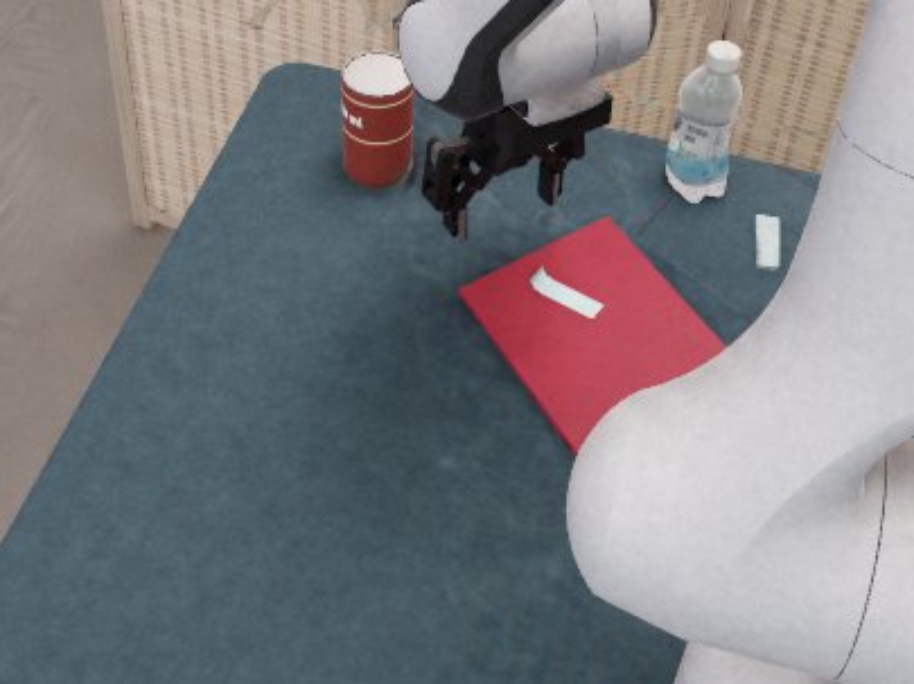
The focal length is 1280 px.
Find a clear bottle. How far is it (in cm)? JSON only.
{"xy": [691, 123], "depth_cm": 117.8}
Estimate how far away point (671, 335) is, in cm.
106.6
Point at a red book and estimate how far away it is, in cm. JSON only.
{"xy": [560, 342], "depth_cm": 106.8}
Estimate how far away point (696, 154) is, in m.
1.197
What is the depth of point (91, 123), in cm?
236.2
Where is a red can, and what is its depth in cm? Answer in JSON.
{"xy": [373, 138], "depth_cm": 116.6}
